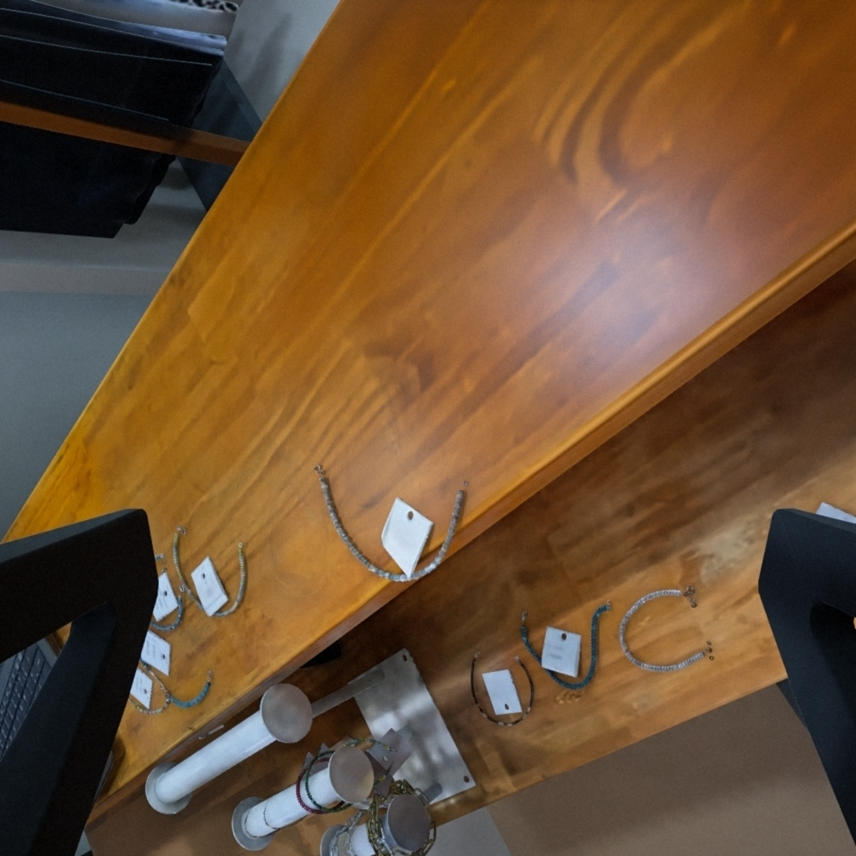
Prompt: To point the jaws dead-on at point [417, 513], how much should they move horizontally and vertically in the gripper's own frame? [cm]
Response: left 1.1 cm; down 16.7 cm

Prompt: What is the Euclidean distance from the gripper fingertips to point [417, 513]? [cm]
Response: 33.6 cm

